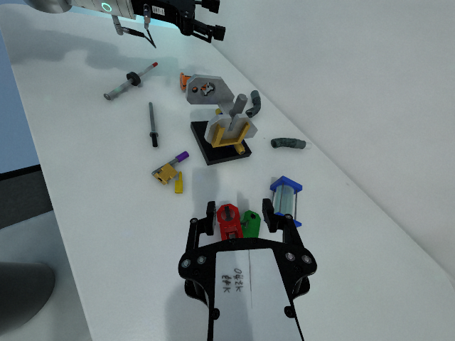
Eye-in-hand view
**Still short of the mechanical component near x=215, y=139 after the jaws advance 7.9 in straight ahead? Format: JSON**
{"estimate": false}

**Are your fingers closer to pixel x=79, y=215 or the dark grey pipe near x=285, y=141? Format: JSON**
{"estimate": "pixel x=79, y=215"}

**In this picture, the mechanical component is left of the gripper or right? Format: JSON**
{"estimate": "left"}

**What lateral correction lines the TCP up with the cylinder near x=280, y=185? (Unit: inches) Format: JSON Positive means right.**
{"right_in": 3.8}

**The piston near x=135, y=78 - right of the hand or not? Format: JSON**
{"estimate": false}

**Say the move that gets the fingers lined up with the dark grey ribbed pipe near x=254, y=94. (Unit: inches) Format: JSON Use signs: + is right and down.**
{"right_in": 2.9, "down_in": -4.9}

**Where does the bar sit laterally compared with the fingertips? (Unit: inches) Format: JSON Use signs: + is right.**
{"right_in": -6.1}

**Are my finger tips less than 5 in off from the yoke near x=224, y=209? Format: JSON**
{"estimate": true}

